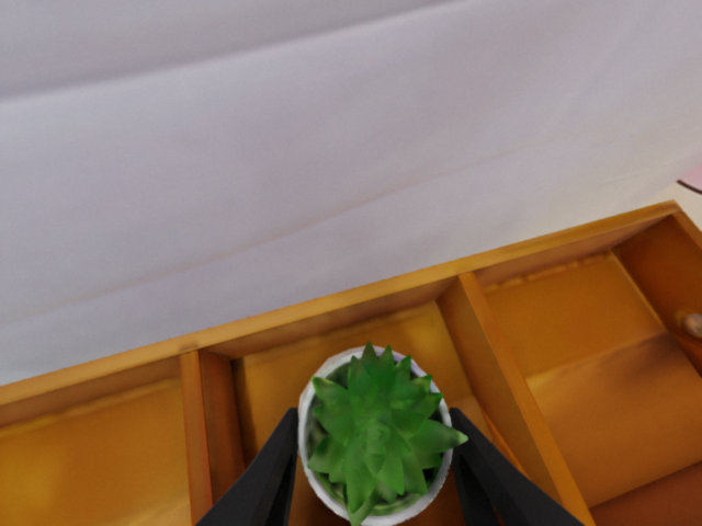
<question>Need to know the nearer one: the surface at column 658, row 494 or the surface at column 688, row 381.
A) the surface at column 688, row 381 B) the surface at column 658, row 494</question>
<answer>B)</answer>
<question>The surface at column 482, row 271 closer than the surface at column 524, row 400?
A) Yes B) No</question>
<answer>B)</answer>
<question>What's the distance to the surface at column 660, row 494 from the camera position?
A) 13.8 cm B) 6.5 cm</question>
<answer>A)</answer>
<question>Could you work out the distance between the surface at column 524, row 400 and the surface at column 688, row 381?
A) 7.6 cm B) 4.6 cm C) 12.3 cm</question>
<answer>C)</answer>
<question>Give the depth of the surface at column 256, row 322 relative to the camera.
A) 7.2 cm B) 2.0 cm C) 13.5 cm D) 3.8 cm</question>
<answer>C)</answer>
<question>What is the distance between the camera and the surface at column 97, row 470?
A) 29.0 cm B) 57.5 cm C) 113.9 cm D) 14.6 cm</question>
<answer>D)</answer>
